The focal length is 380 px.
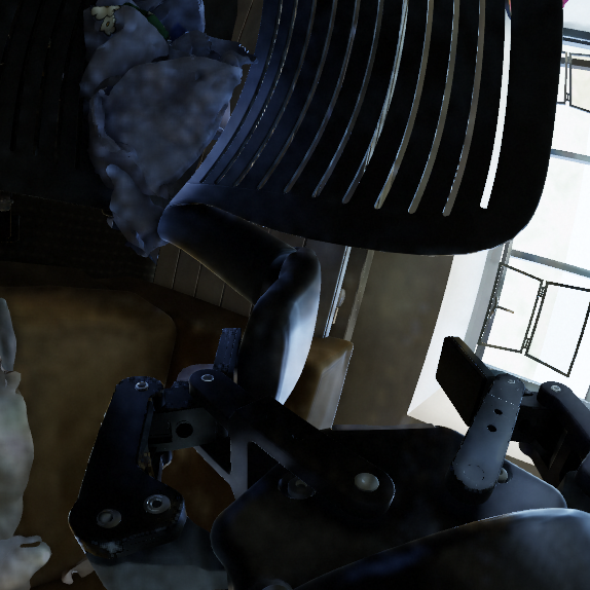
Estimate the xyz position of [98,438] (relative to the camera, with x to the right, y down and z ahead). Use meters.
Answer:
(-0.046, 0.033, 0.077)

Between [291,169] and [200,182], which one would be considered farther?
[200,182]

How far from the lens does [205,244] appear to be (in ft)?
1.114

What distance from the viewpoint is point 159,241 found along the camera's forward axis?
1.312 feet

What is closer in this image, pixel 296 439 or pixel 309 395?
pixel 296 439

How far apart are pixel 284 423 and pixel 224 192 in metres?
0.279

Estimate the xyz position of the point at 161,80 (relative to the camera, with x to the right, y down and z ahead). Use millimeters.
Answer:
(-128, -212, 320)

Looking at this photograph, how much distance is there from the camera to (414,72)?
0.306 meters

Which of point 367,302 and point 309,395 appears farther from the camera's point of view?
point 367,302

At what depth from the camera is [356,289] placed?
668 millimetres

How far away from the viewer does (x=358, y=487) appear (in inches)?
2.66

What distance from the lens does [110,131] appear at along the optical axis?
1.095 ft

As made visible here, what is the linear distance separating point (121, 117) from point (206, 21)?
0.245 m

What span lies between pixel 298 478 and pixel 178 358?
557mm

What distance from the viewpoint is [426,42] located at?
2.123 feet

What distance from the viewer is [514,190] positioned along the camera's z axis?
0.269 m

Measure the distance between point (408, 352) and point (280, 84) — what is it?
19.08 inches
